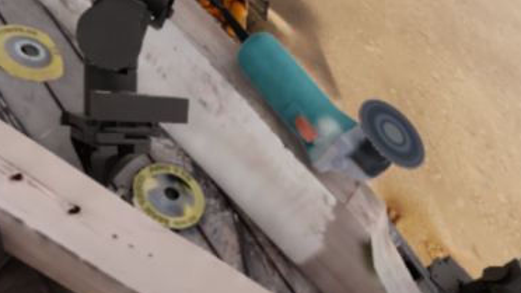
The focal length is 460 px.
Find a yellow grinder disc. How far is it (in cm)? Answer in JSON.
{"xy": [157, 177], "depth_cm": 63.5}
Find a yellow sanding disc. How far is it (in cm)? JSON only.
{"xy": [3, 37], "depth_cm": 62.5}
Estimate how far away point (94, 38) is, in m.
0.409
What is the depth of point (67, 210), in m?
0.424
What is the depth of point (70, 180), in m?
0.440
